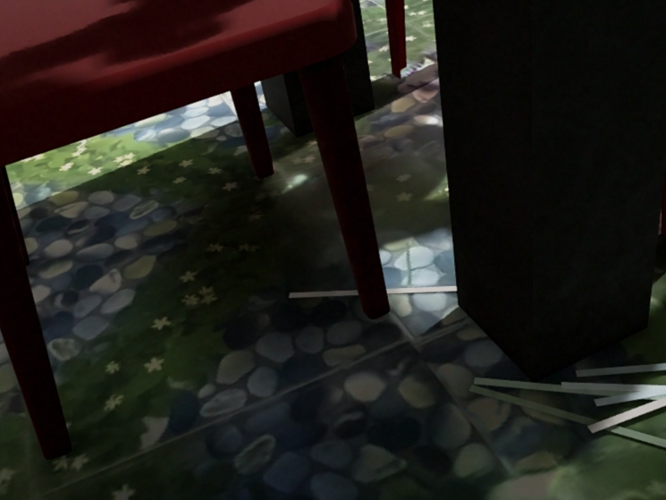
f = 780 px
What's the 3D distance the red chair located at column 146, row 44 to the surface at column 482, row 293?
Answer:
15.8 in
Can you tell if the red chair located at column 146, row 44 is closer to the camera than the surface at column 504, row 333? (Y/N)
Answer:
Y
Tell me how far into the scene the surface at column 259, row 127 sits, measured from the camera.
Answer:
43.3 in
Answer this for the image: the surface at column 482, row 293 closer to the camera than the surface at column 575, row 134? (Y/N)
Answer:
N
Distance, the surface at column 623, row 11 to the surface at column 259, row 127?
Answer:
24.3 in
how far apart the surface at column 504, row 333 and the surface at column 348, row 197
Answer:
8.2 in
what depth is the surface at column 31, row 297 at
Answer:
27.4 in
